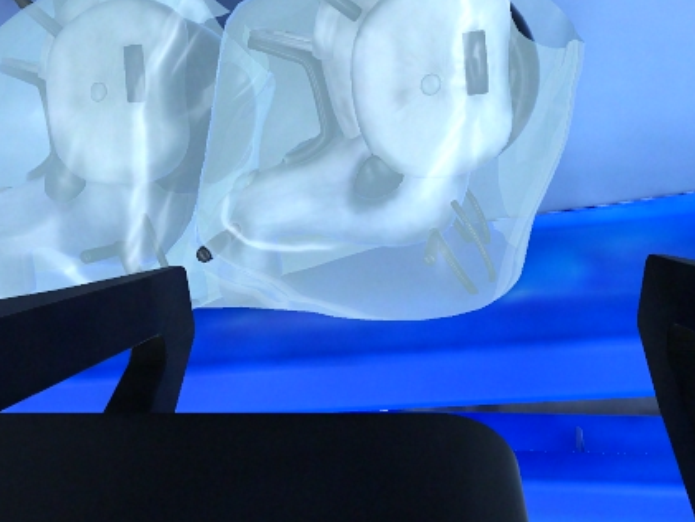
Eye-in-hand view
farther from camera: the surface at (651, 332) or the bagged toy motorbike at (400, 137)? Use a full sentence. Of the surface at (651, 332) and the bagged toy motorbike at (400, 137), the one with the larger depth is the bagged toy motorbike at (400, 137).
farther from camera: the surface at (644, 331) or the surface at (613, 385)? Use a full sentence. Of the surface at (644, 331) and the surface at (613, 385), the one with the larger depth is the surface at (613, 385).
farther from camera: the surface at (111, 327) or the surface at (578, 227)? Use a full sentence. Of the surface at (111, 327) and the surface at (578, 227), the one with the larger depth is the surface at (578, 227).
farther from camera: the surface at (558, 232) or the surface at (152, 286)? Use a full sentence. Of the surface at (558, 232) and the surface at (152, 286), the one with the larger depth is the surface at (558, 232).
